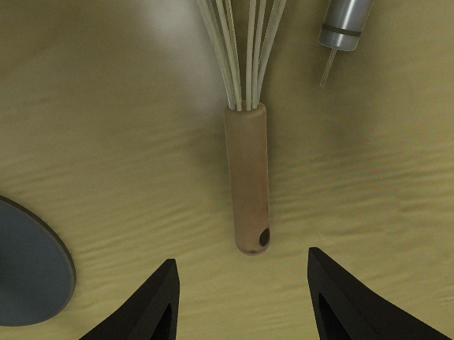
Input: Please state the horizontal and vertical adjustment that aligns the gripper's axis with the spot at pixel (3, 286). (in inches)
Output: 7.3 in to the left and 4.5 in down to line up with the spot at pixel (3, 286).
Input: From the wrist camera, does the large steel whisk located at (348, 20) show up left or right of the gripper?
Output: Right for the large steel whisk located at (348, 20).
Input: How much lateral travel brings the tool tip in line with the spot at pixel (29, 299) (inches)?
Output: 6.6 in to the left, approximately.
Input: The gripper tips — how far from the wooden handled whisk located at (241, 161) (inches)?
Output: 2.6 in from the fingertips.
